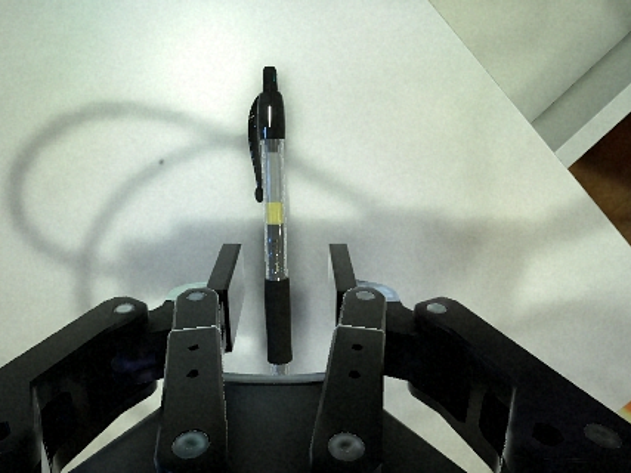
1. Please report the distance between the lens and the black pen seen at (269,172). Measure in cm. Reply in plain English.
Looks like 19.5 cm.
2. Please report the distance between the lens and point (185,76). Measure in cm. Reply in plain English.
Looks like 19.8 cm.
3. Please report the distance between the lens and point (458,275). Measure in cm. Reply in plain English.
Looks like 21.8 cm.
4. Please report the distance between the lens and point (305,0). Measure in cm. Reply in plain English.
Looks like 19.6 cm.
5. Please report the distance between the lens and point (62,330). Measure in cm. Reply in plain English.
Looks like 11.4 cm.
